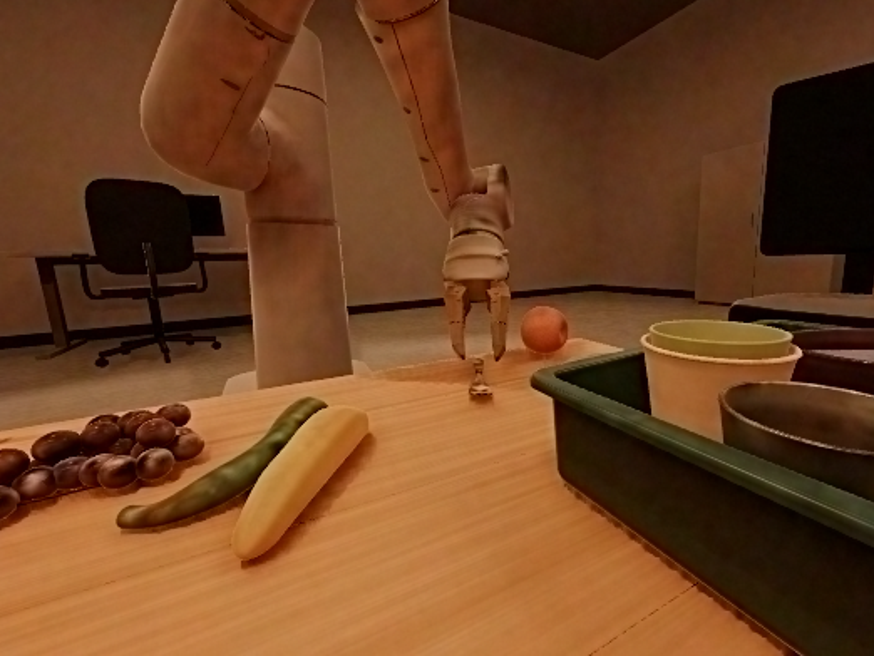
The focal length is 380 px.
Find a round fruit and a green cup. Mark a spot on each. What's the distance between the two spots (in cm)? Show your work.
Round fruit: pixel (539, 338), depth: about 56.5 cm
Green cup: pixel (688, 342), depth: about 22.7 cm
Difference in the image plane: about 5.0 cm
Depth difference = 56.5 - 22.7 = 33.8 cm
Straight-line distance = sqrt(difference in the image plane^2 + depth difference^2) = sqrt(5.0^2 + 33.8^2) = 34.2 cm
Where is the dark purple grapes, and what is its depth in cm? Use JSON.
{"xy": [116, 452], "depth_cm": 28.9}
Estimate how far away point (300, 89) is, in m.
0.641
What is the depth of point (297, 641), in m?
0.157
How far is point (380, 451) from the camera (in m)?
0.313
